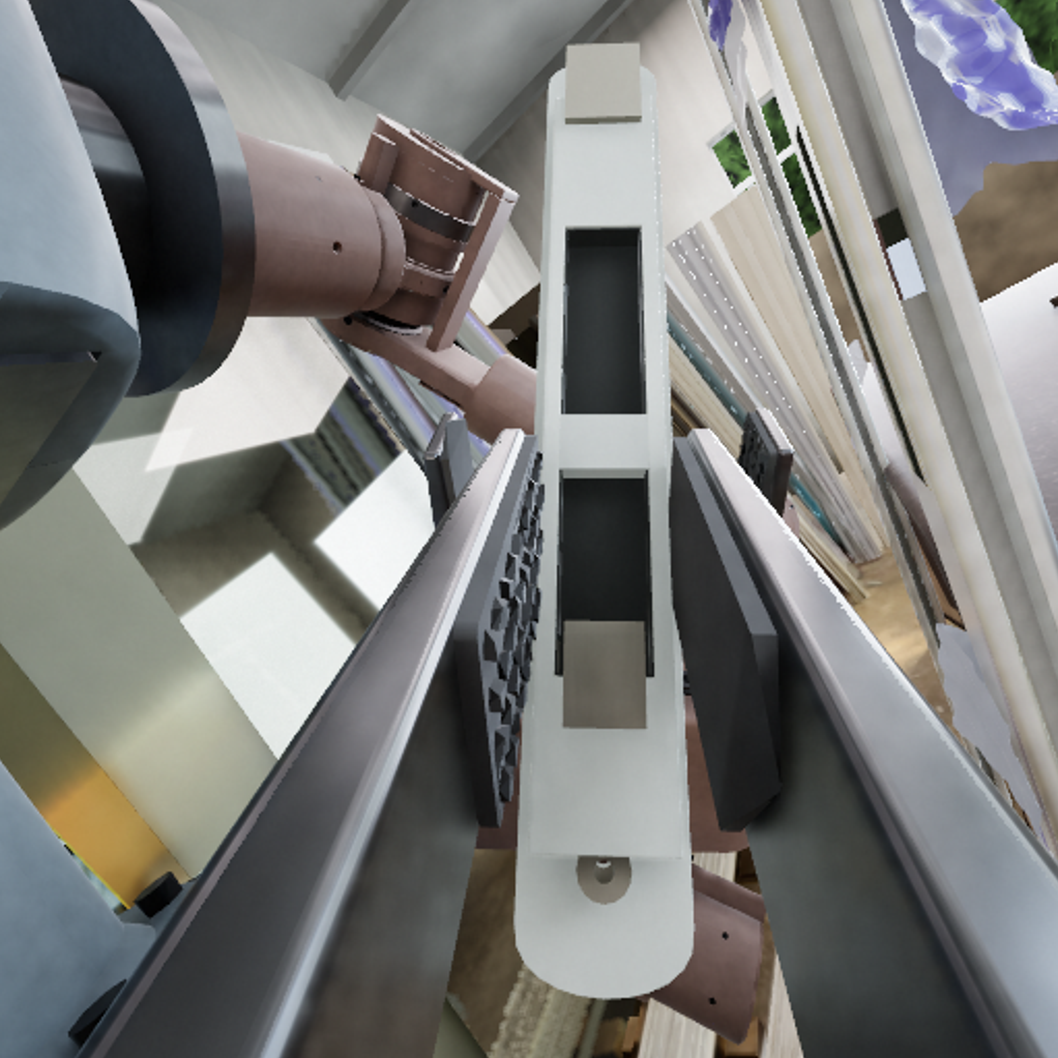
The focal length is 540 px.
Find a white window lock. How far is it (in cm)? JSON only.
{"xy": [634, 765], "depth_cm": 7.6}
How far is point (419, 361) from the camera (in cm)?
42.2
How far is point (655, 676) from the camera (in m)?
0.08
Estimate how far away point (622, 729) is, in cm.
7.8
